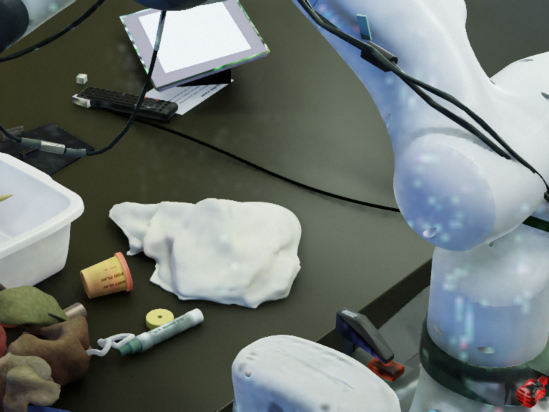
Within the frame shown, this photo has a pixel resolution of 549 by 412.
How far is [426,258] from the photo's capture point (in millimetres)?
1842

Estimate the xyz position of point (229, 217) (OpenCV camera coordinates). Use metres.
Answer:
(-0.060, 0.015, 1.786)

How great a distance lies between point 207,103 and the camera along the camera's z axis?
2221 millimetres

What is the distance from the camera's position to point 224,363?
1.640 metres

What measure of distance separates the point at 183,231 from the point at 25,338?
316mm

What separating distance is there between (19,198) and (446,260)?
82.8 centimetres

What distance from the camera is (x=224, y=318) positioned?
1.718m

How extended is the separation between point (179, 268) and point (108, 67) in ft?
2.207

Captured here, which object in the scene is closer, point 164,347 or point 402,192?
point 402,192

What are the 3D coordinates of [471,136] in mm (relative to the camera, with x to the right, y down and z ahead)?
(152, -54, 1036)

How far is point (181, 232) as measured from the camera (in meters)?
1.803

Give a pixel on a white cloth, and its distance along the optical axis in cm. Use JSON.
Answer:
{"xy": [226, 247], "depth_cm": 176.2}

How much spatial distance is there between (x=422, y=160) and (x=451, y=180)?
0.098ft

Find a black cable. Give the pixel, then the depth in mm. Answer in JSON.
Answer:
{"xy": [387, 207], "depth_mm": 1930}

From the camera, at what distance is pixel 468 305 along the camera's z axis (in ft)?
3.797

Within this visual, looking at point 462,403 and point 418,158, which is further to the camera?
point 462,403

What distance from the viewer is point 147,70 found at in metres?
2.227

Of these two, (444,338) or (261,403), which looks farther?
(444,338)

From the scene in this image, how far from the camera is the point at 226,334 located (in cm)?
169.0
